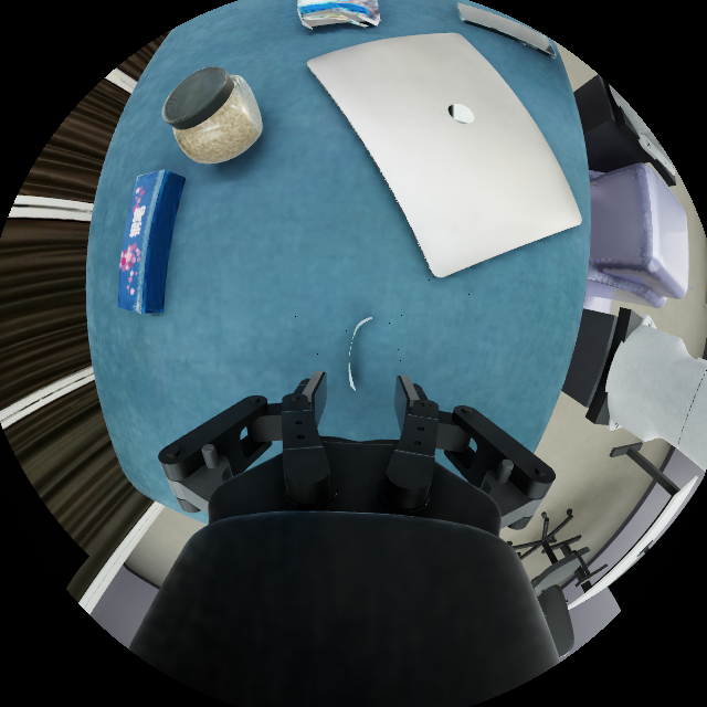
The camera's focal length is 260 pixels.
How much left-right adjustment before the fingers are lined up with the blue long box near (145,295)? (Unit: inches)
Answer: Relative to the jaws, the side-to-side position of the blue long box near (145,295) is 9.2 inches to the left.
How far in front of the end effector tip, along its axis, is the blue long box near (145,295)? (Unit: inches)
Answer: The approach depth from the fingertips to the blue long box near (145,295) is about 2.5 inches.
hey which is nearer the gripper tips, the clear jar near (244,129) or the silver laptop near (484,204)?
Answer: For the clear jar near (244,129) versus the silver laptop, the item nearer the tool tip is the silver laptop.
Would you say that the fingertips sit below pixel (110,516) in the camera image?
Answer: No.
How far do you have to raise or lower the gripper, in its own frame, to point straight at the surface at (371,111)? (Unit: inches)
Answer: In gripper coordinates, the vertical correction needed to align with the surface at (371,111) is 9.7 inches up.
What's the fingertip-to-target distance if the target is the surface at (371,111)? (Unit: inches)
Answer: Right now, the surface at (371,111) is 10.2 inches from the gripper tips.
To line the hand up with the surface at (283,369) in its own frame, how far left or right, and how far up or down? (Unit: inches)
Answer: To center the surface at (283,369) on the tool axis, the gripper moves 3.2 inches to the left and 0.8 inches down.
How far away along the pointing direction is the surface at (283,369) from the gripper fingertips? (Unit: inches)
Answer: Only counting the approach direction, the surface at (283,369) is forward of the fingertip plane by 3.8 inches.
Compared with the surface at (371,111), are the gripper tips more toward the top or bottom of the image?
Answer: The gripper tips are closer to the bottom edge than the surface at (371,111).
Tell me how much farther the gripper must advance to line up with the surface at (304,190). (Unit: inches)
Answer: The approach depth from the fingertips to the surface at (304,190) is about 3.8 inches.
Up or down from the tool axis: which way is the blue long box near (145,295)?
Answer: In gripper coordinates, the vertical direction toward the blue long box near (145,295) is up.
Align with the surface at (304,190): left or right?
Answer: Relative to my fingers, the surface at (304,190) is on my left.
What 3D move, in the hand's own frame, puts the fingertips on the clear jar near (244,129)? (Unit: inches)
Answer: Measured from the fingertips in the gripper frame, the clear jar near (244,129) lies 3.9 inches to the left, 8.2 inches up and 1.7 inches forward.
